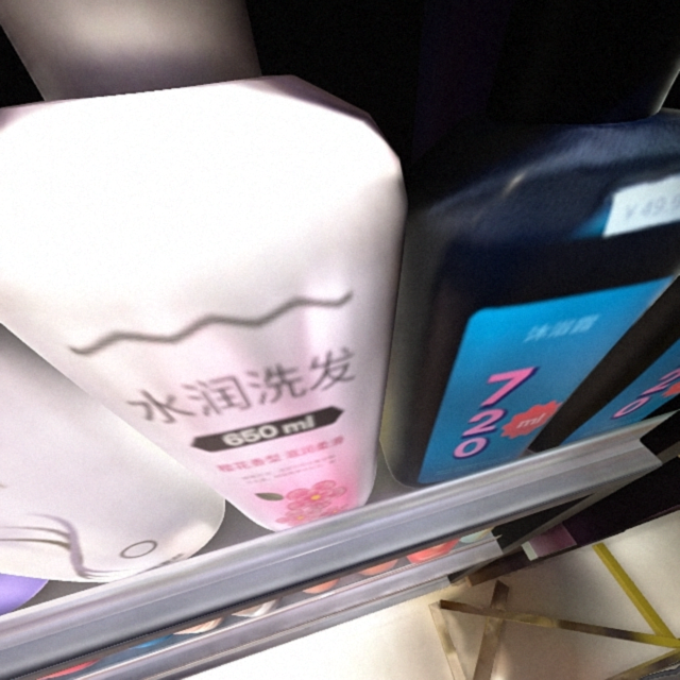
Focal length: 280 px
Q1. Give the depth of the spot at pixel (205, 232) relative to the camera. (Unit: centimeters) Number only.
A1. 4

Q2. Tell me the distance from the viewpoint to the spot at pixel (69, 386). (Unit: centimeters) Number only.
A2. 7

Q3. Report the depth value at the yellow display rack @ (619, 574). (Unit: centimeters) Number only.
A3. 70

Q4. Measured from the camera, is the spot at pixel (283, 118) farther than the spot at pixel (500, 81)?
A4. No.

